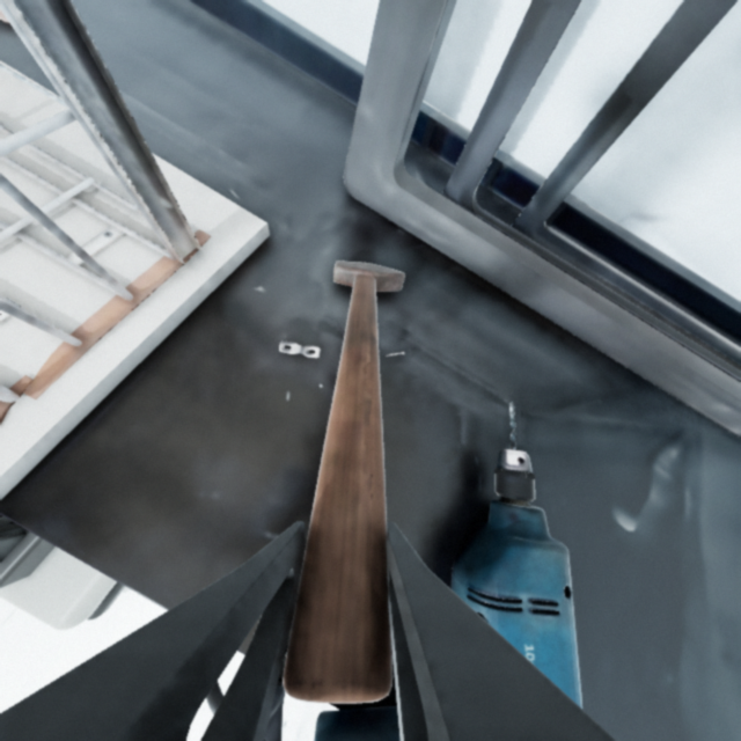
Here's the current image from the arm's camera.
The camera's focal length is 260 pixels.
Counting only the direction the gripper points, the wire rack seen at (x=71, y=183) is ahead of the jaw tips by 17.8 cm.
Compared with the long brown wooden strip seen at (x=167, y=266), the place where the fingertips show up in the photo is lower.
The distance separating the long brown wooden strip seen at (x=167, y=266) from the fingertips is 27.0 cm.
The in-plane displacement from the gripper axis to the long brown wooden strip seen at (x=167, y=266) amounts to 17.3 cm left and 13.3 cm up.
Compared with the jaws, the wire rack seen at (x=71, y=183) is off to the left.
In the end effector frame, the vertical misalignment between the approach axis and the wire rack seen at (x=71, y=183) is 21.1 cm up.
